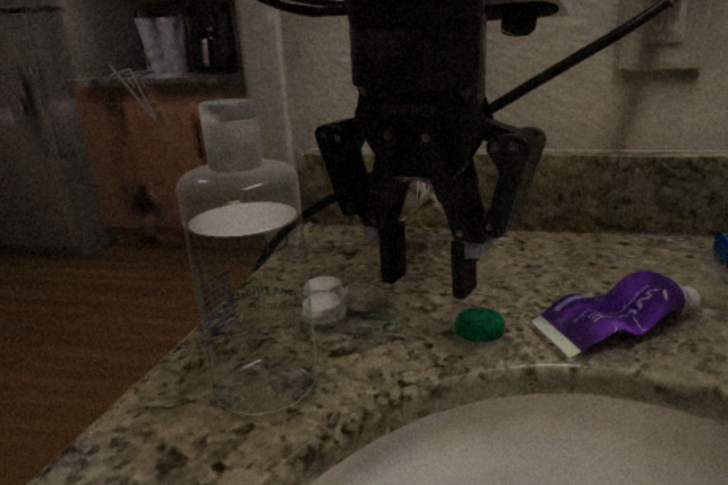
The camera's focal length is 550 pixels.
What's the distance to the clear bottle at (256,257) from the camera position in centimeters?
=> 25.9 cm.
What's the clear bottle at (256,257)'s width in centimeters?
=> It measures about 5.5 cm.
